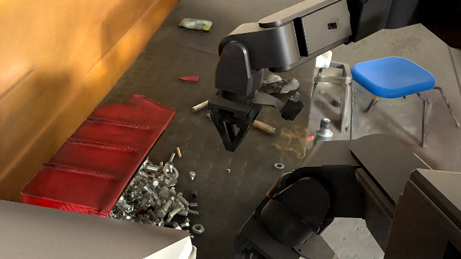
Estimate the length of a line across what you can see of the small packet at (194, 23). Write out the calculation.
Physical span ≈ 8.4 cm
Opposite edges: (180, 22), (211, 26)
Span in pixels = sqrt((211 - 180)^2 + (26 - 22)^2) = 31 px
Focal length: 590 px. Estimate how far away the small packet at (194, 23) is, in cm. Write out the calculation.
Distance from the camera = focal length * physical span / span in pixels = 590 * 8.4 / 31 = 159.9 cm
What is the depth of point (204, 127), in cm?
115.0
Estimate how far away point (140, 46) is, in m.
1.43
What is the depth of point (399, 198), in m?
0.42
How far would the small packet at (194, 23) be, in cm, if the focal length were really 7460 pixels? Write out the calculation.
Distance from the camera = focal length * physical span / span in pixels = 7460 * 8.4 / 31 = 2021.4 cm
